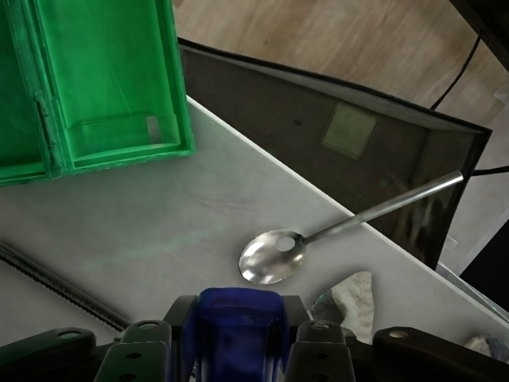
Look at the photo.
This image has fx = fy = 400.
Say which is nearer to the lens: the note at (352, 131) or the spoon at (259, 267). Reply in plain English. Out of the note at (352, 131) and the spoon at (259, 267), closest to the camera is the spoon.
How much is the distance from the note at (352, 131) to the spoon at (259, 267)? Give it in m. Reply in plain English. A straight line from the note at (352, 131) to the spoon at (259, 267) would be 0.245 meters long.
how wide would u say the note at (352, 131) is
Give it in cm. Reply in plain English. Side to side, the width of the note at (352, 131) is about 4.8 centimeters.
